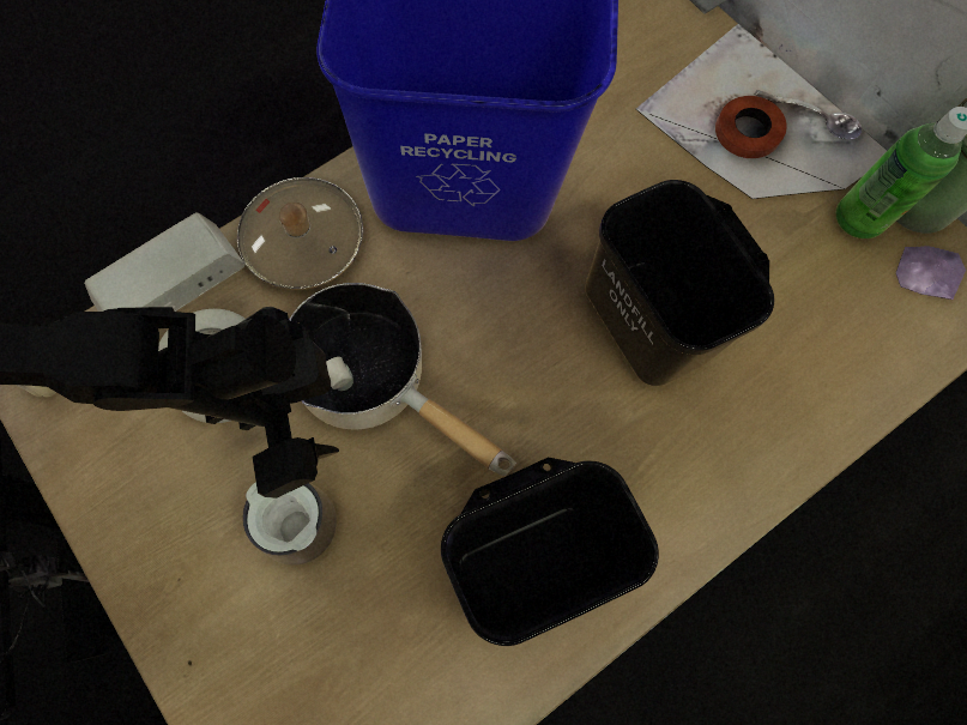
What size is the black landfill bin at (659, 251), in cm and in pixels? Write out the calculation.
Physical size ≈ 19.7 cm
Edge pixels: (626, 197), (723, 349)
Apparent size = √((723 − 626)² + (349 − 197)²) = 180 px
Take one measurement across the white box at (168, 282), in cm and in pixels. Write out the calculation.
Physical size ≈ 9.2 cm
Edge pixels: (144, 243), (183, 306)
Apparent size = √((183 − 144)² + (306 − 243)²) = 74 px
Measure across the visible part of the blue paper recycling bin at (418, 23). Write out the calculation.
Physical size ≈ 25.6 cm
Edge pixels: (328, 80), (600, 96)
Apparent size = √((600 − 328)² + (96 − 80)²) = 272 px
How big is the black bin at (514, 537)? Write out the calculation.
Physical size ≈ 19.3 cm
Edge pixels: (452, 587), (637, 502)
Apparent size = √((637 − 452)² + (587 − 502)²) = 204 px
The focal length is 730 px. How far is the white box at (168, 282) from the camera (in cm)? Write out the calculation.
Distance from the camera = focal length × physical size ÷ apparent size = 730 × 9.2 ÷ 74 = 90.8 cm
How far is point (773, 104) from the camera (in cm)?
100.9
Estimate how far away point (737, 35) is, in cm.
107.2
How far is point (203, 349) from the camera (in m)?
0.58
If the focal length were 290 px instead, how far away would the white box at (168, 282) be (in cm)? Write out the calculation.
Distance from the camera = focal length × physical size ÷ apparent size = 290 × 9.2 ÷ 74 = 36.1 cm
